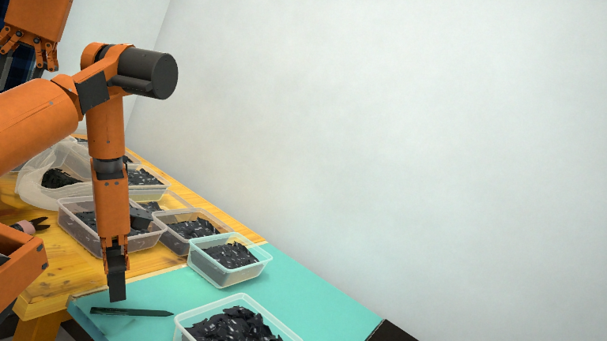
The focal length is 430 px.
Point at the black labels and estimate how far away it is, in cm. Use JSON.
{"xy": [226, 329], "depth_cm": 69.1}
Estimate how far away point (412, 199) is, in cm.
102.2
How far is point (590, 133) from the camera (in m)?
0.87
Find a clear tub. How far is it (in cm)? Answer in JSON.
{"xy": [73, 229], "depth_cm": 78.2}
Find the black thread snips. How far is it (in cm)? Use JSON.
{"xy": [30, 226], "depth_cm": 73.6}
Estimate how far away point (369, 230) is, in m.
1.07
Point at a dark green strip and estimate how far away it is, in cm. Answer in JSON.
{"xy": [143, 312], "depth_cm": 68.2}
